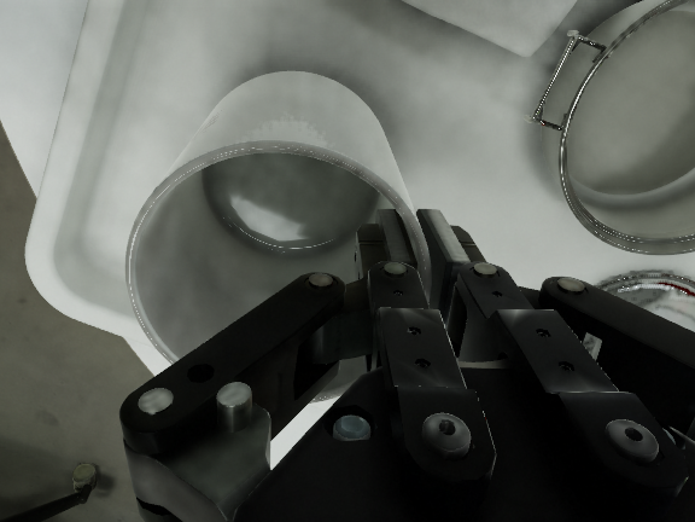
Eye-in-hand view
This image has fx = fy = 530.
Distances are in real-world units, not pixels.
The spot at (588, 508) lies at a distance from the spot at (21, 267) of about 1237 mm.
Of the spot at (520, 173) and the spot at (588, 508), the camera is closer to the spot at (588, 508).
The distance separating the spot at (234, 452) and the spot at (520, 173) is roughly 201 mm.
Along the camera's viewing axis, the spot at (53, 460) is 1339 mm out.
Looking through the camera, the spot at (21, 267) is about 1073 mm away.
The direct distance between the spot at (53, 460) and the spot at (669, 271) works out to 1516 mm.
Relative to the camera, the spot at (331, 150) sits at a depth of 122 mm.
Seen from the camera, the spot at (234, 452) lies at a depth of 85 mm.
